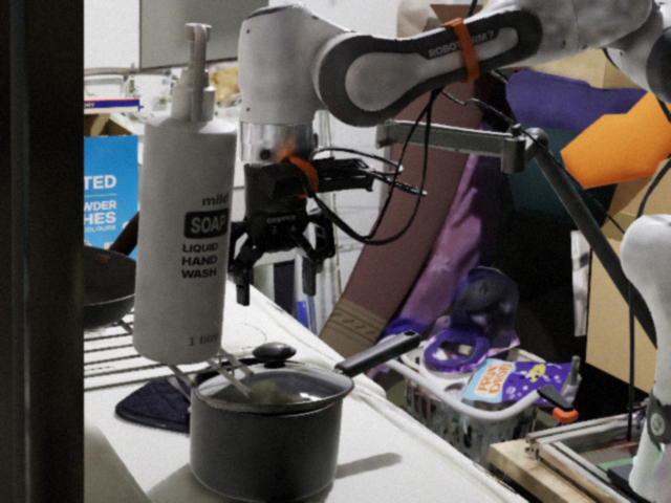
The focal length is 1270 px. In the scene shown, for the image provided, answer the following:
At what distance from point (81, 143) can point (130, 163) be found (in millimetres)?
1689

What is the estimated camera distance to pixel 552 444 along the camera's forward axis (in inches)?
77.54

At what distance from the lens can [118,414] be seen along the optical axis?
1.715 m

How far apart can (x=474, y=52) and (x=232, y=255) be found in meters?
0.358

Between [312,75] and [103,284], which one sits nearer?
[103,284]

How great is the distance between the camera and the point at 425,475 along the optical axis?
1.613m

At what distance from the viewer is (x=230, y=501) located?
1513mm

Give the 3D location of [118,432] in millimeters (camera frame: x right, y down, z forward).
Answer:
(-286, 239, 1675)

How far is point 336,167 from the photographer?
143.1cm

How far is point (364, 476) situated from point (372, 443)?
9.8 centimetres

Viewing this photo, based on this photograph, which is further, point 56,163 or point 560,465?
point 560,465

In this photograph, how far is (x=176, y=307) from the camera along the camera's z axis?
1.082m

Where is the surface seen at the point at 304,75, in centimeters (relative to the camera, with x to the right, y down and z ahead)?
(-3.5, -19.9, 143.7)

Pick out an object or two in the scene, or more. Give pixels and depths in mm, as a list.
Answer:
- white tall bottle (188, 158): 1045 mm
- glass lid (315, 385): 1492 mm
- dark potholder (163, 405): 1737 mm

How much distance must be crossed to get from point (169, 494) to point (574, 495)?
654mm

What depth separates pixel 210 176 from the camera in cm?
105.5

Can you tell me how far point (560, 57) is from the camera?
1.482 m

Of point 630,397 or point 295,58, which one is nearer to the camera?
point 295,58
